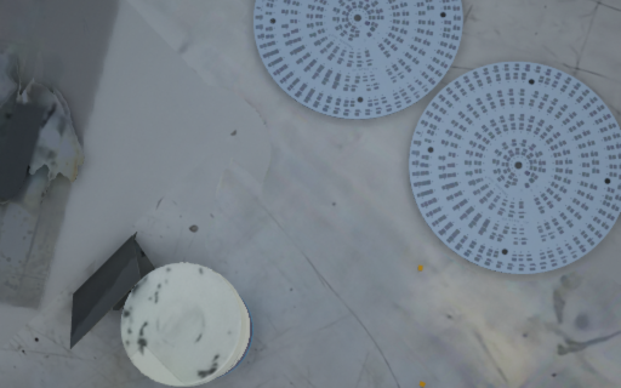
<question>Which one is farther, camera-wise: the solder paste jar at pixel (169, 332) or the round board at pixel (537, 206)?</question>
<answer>The farther one is the round board.</answer>
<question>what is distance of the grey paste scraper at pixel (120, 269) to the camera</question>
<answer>Roughly 502 mm from the viewpoint.</answer>
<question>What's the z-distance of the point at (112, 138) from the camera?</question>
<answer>Somewhere near 560 mm.</answer>
